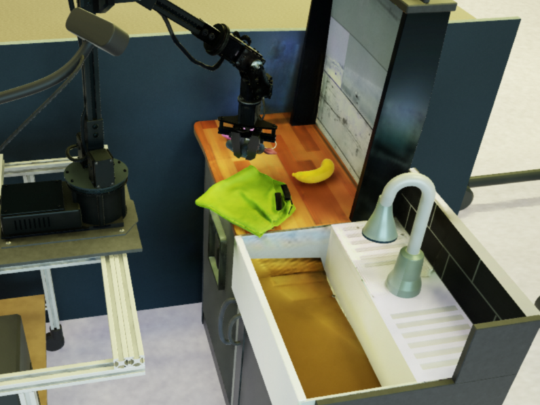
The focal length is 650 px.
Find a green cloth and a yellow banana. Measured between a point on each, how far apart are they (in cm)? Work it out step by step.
Green cloth: pixel (268, 206), depth ≈ 110.1 cm
Yellow banana: pixel (323, 173), depth ≈ 116.4 cm
Difference in the image plane ≈ 12.2 cm
Depth difference = 116.4 - 110.1 = 6.3 cm
Total distance = √(difference in the image plane² + depth difference²) = √(12.2² + 6.3²) = 13.7 cm
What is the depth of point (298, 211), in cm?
110.8
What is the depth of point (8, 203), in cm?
99.9
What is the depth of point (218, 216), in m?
1.267
